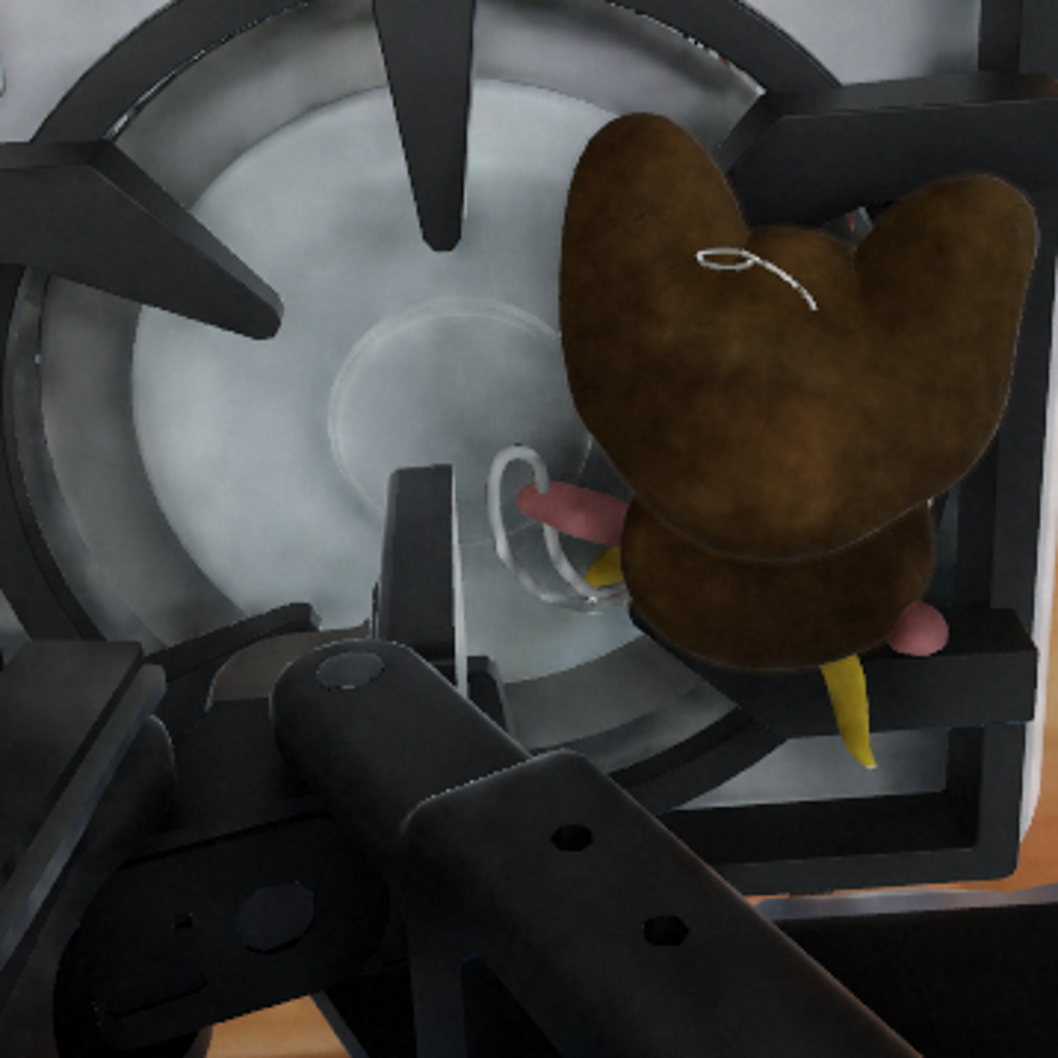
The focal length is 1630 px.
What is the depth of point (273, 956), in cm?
11.3
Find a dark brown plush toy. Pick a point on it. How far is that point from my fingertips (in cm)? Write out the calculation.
Where the fingertips would meet: at (770, 502), depth ~ 16.8 cm
Dark brown plush toy: at (820, 385), depth ~ 14.6 cm
Forward = object depth - fingertip depth = 14.6 - 16.8 = -2.2 cm
Right of the fingertips ~ 0.1 cm
Down from the fingertips ~ -1.2 cm
Distance = sqrt(forward**2 + right**2 + down**2) = sqrt((-2.2)**2 + 0.1**2 + (-1.2)**2) = 2.5 cm
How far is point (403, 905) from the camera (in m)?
0.098
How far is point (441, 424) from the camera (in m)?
0.188
